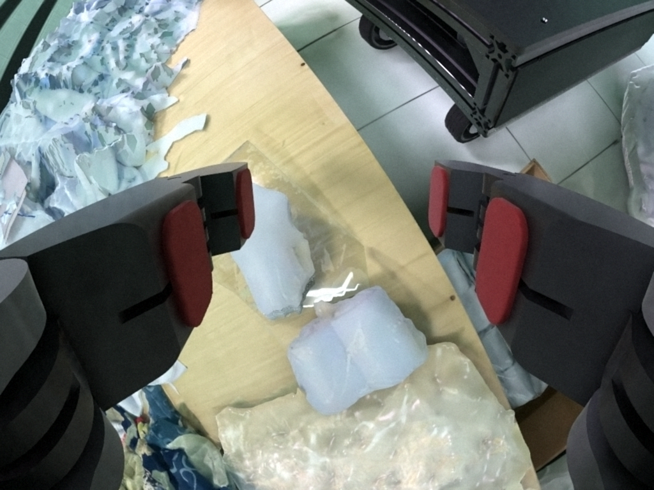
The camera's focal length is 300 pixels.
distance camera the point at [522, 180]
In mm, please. 90
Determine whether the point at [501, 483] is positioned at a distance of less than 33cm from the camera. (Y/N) Y
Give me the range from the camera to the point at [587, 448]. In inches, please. 1.2
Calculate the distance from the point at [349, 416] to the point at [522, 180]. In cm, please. 24.2
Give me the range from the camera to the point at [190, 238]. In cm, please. 7.8
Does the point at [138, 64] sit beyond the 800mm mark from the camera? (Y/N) N
